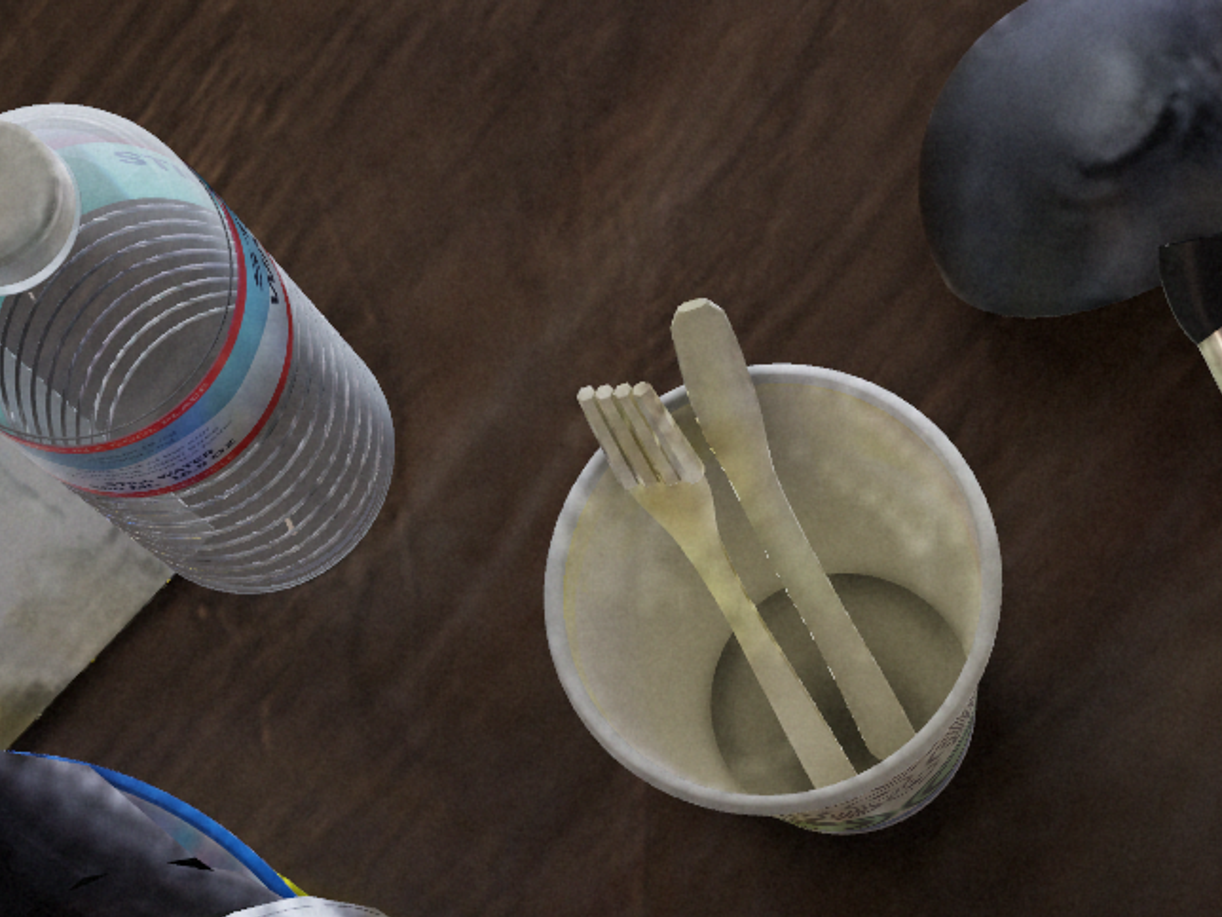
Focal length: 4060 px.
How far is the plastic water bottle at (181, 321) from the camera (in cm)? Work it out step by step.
Real size ≈ 6.3 cm
Opposite edges: (57, 480), (251, 233)
Size in pixels = √((251 − 57)² + (480 − 233)²) = 314 px
Distance from the camera = focal length × real size ÷ size in pixels = 4060 × 6.3 ÷ 314 = 81.5 cm
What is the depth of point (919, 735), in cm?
76.3
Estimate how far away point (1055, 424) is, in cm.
89.1
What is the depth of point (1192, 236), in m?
0.83
